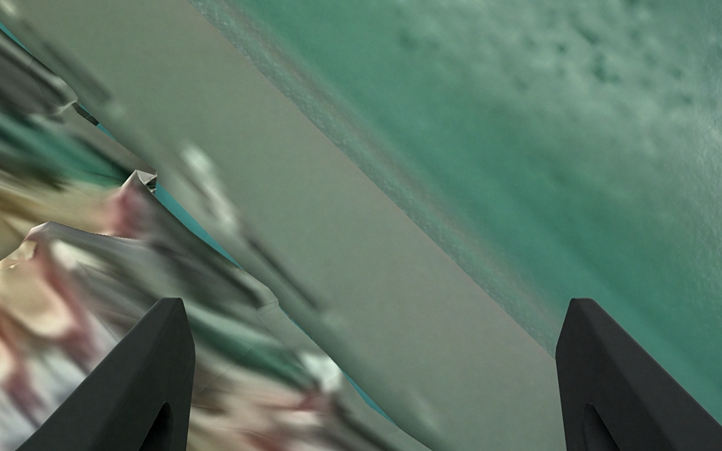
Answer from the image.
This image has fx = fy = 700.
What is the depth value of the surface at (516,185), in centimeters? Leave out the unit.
22.7
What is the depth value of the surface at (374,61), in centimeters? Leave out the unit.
23.3
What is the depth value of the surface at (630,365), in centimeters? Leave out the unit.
8.5
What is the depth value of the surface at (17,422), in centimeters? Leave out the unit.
15.9
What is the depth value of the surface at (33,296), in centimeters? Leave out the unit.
16.2
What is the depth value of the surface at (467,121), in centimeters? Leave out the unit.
23.0
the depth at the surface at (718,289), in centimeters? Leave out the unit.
22.3
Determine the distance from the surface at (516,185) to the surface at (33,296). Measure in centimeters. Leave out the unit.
14.6
